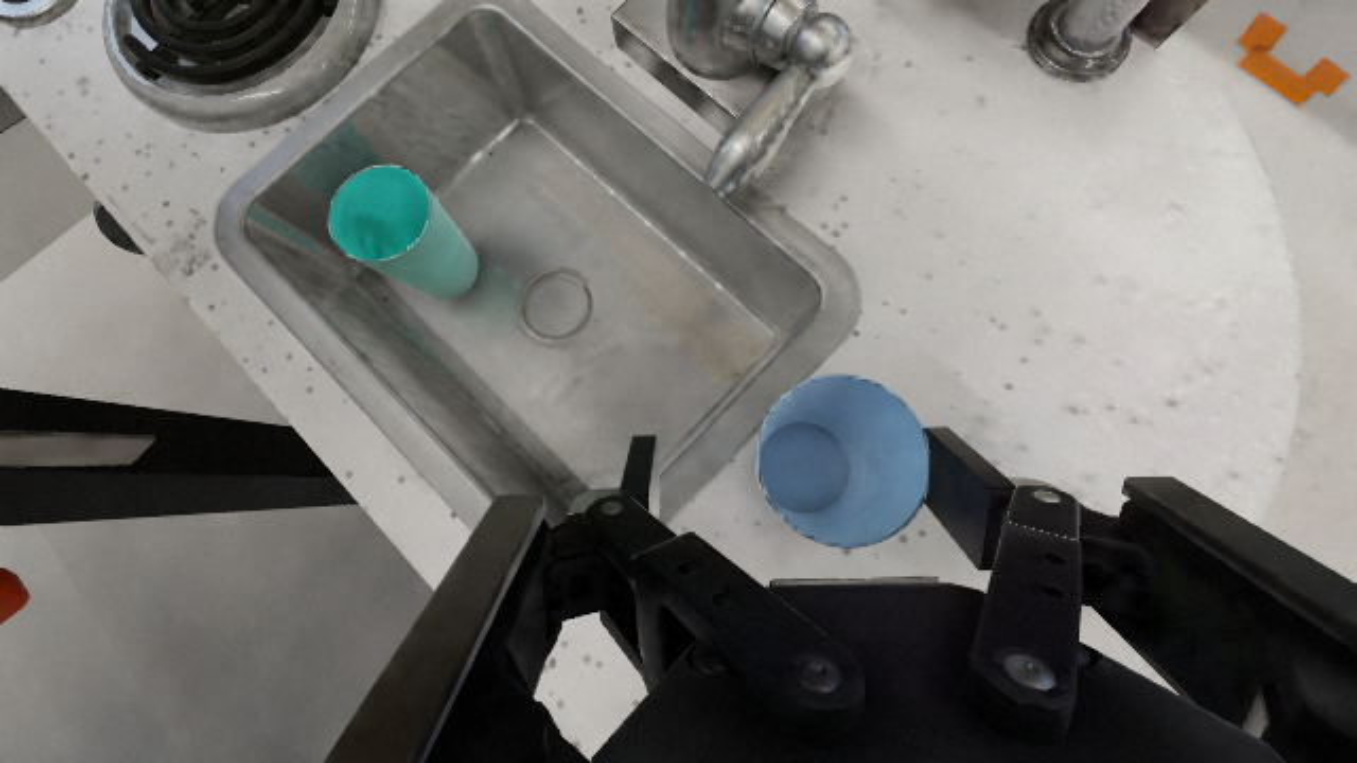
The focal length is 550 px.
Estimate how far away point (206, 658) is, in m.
0.758
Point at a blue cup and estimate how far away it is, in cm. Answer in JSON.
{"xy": [855, 497], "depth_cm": 19.7}
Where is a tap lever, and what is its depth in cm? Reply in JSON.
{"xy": [804, 45], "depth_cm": 19.7}
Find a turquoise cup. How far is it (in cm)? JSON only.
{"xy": [401, 219], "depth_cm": 28.9}
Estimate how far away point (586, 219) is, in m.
0.315
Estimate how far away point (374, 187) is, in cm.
26.4
